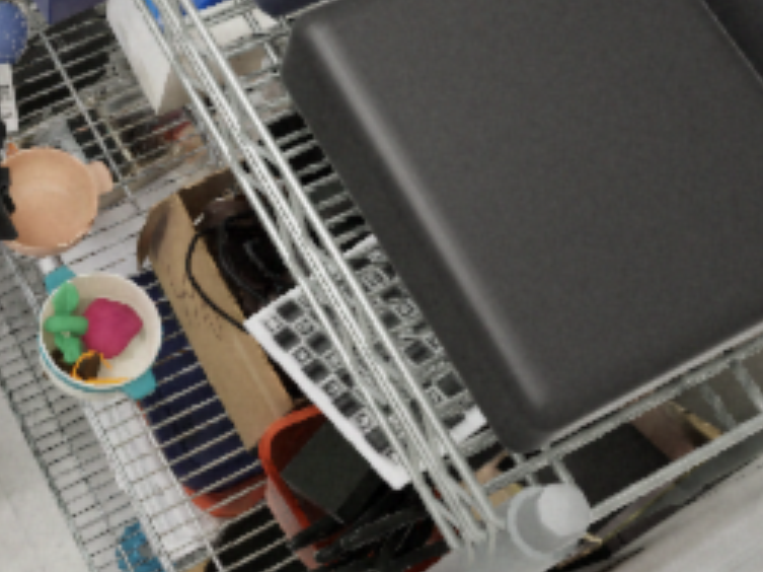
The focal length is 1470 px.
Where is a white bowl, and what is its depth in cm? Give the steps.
Location: (113, 290)
Edge pixels: (93, 401), (104, 274)
Apparent size = sqrt((104 - 93)^2 + (401 - 274)^2) = 127 px
Real size: about 13.3 cm
Depth = focal length * real size / apparent size = 1470 * 13.3 / 127 = 153.9 cm
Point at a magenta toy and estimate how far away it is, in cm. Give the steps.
Location: (101, 317)
Edge pixels: (52, 316), (127, 344)
Apparent size = sqrt((127 - 52)^2 + (344 - 316)^2) = 80 px
Real size: about 8.3 cm
Depth = focal length * real size / apparent size = 1470 * 8.3 / 80 = 152.5 cm
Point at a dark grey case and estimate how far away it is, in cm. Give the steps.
Location: (673, 168)
Edge pixels: (389, 261), (738, 49)
Apparent size = sqrt((738 - 389)^2 + (261 - 49)^2) = 408 px
Real size: about 19.2 cm
Depth = focal length * real size / apparent size = 1470 * 19.2 / 408 = 69.2 cm
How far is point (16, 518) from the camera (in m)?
2.195
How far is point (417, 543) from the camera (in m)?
1.209
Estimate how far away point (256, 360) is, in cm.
136.1
